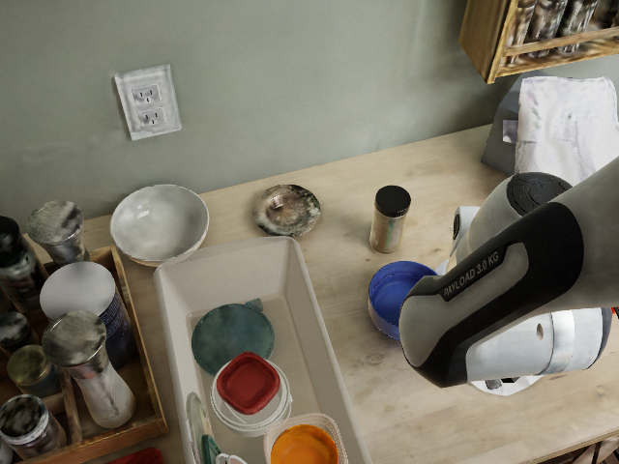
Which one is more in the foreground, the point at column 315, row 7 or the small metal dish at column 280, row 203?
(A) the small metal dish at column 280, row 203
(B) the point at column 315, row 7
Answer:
B
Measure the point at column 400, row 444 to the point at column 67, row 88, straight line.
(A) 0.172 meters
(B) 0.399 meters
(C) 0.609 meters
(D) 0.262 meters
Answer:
C
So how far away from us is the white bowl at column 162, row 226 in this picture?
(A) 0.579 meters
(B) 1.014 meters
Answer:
B
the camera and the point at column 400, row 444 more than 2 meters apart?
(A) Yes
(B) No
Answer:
B
